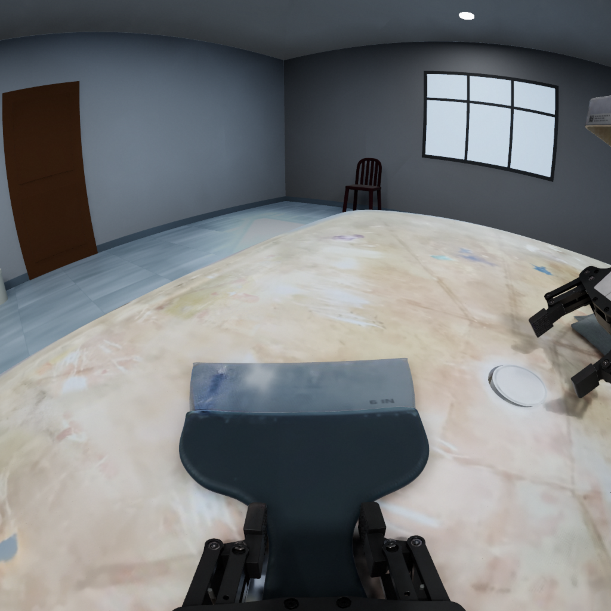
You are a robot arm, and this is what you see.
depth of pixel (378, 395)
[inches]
7.7 inches.
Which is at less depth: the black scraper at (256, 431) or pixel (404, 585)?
Pixel (404, 585).
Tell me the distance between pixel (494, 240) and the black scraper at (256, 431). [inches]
25.8 inches.
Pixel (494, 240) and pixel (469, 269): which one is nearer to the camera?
Pixel (469, 269).
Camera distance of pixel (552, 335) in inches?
10.1 inches.
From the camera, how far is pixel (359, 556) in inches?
4.2 inches.
